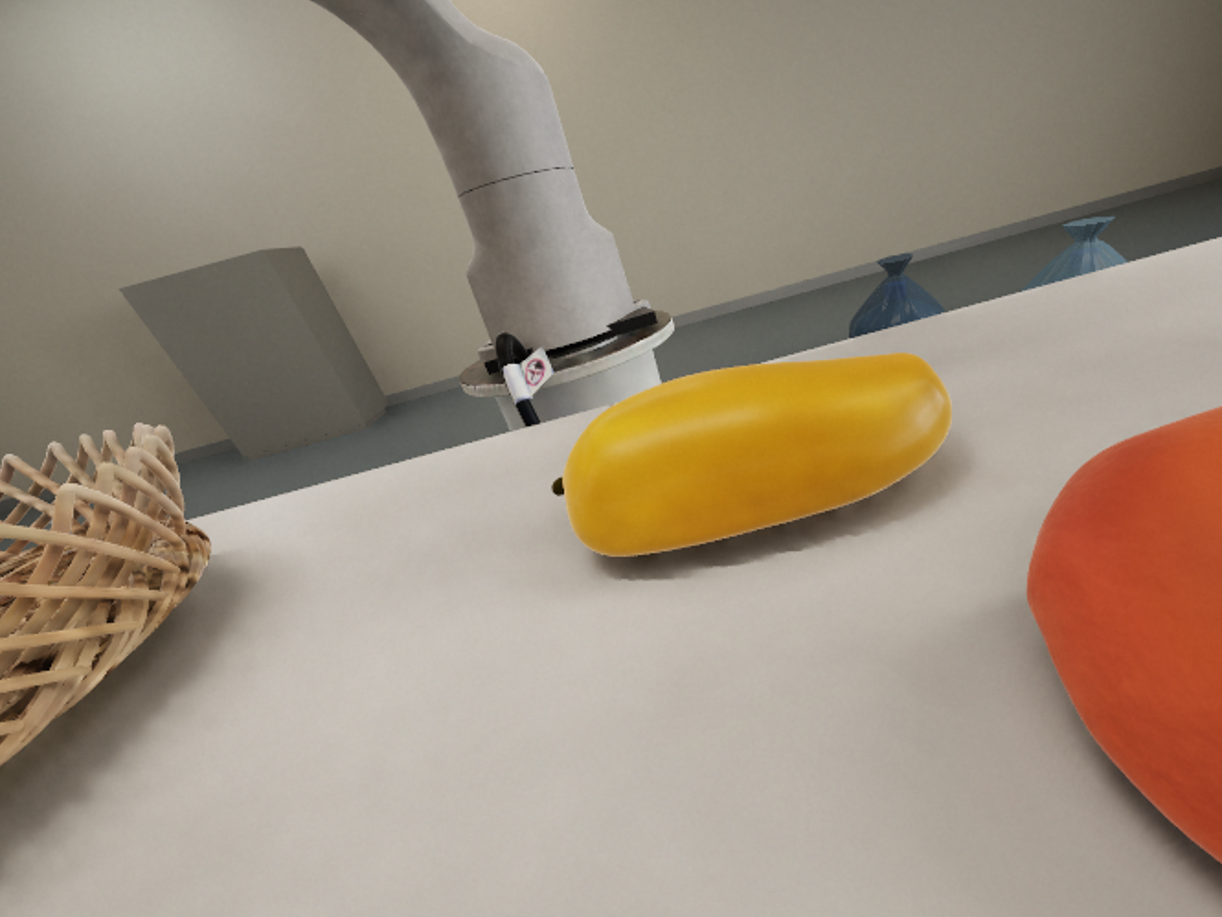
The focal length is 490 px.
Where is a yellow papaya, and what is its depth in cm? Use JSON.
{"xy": [758, 419], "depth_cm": 13.4}
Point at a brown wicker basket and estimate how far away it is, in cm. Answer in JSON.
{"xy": [52, 636], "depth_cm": 12.4}
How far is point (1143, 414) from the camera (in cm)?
15.6
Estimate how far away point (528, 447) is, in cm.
26.1
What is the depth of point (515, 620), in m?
0.141
